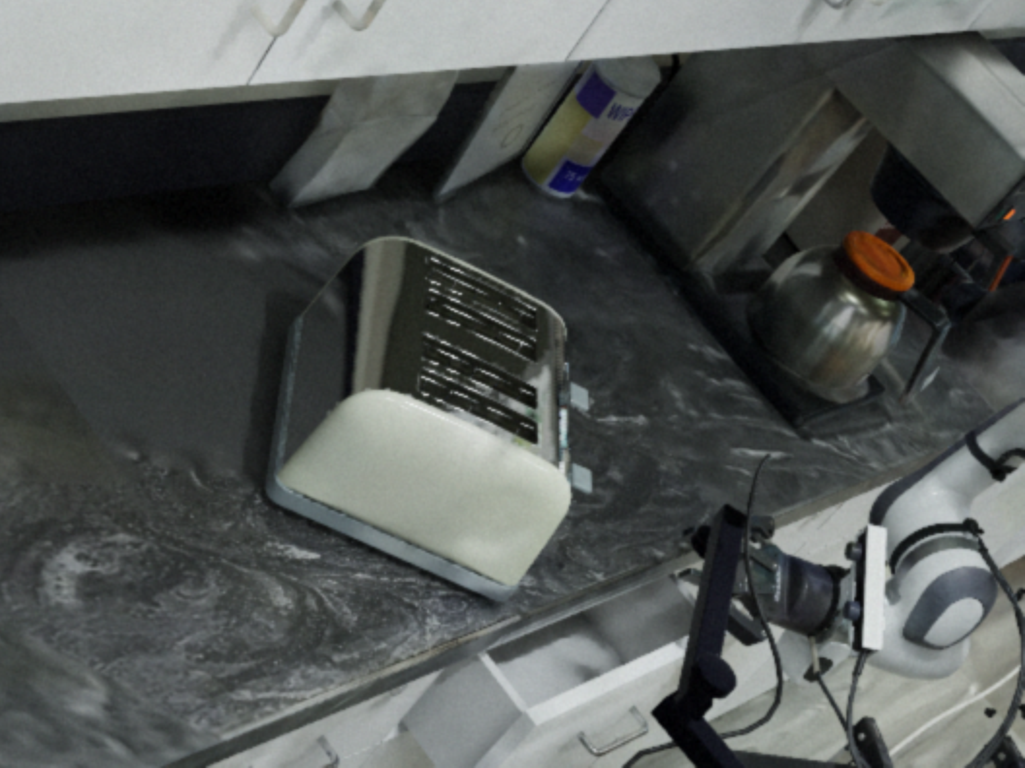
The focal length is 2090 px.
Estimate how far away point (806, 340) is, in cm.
254.0
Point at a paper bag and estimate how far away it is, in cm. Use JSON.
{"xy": [340, 134], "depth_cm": 222.9}
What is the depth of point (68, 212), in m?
2.100
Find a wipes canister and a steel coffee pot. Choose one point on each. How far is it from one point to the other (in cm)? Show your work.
Wipes canister: at (581, 134), depth ≈ 256.7 cm
Steel coffee pot: at (820, 338), depth ≈ 253.1 cm
Offset in the image plane ≈ 38.0 cm
Depth offset = 256.7 - 253.1 = 3.6 cm
Total distance = √(offset in the image plane² + depth offset²) = √(38.0² + 3.6²) = 38.2 cm
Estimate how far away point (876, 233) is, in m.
2.805
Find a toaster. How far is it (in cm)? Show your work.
Pixel: (404, 357)
Edges: (285, 345), (591, 481)
Apparent span = √((591 - 285)² + (481 - 345)²) = 335 px
Real span ≈ 33.4 cm
Distance = focal length · real span / apparent span = 2090 · 33.4 / 335 = 208.4 cm
